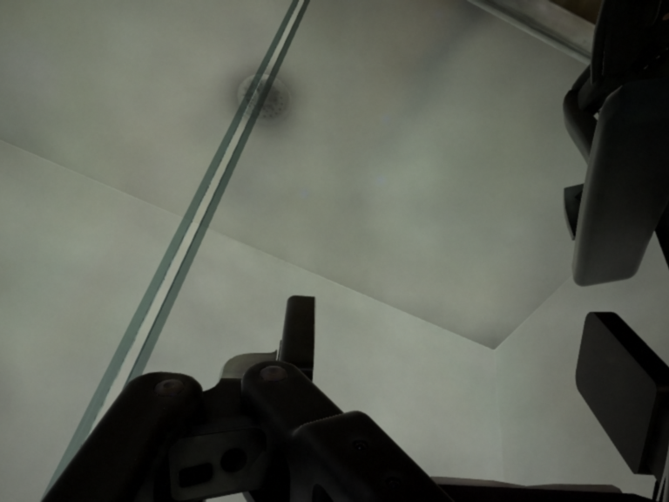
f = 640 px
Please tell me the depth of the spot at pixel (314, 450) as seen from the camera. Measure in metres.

Roughly 0.093 metres.

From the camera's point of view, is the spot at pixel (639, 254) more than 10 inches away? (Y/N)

Y.

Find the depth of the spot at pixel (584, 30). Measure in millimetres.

Roughly 1060 millimetres.

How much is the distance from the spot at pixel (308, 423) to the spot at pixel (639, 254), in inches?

Roughly 16.5 inches.

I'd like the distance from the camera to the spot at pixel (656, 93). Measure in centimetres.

Roughly 30.4 centimetres.

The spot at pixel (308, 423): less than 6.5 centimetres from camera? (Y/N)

N.

